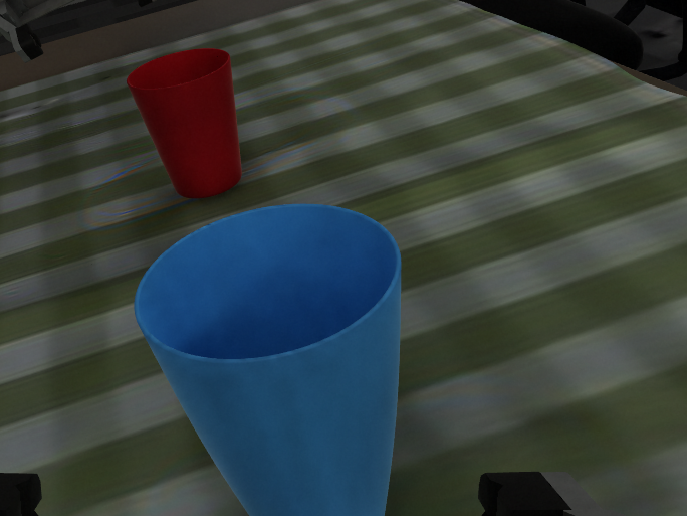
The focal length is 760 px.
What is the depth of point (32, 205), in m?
0.549
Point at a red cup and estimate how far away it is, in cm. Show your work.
Position in the image: (195, 148)
Edge pixels: (176, 52), (192, 198)
Size in the image = √((192 - 176)² + (198 - 52)²) = 147 px
True size ≈ 9.7 cm
Depth = focal length · true size / size in the image = 760 · 9.7 / 147 = 50.1 cm
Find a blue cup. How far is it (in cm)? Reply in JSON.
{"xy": [305, 339], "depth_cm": 26.5}
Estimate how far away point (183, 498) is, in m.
0.298
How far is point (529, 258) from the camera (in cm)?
38.2
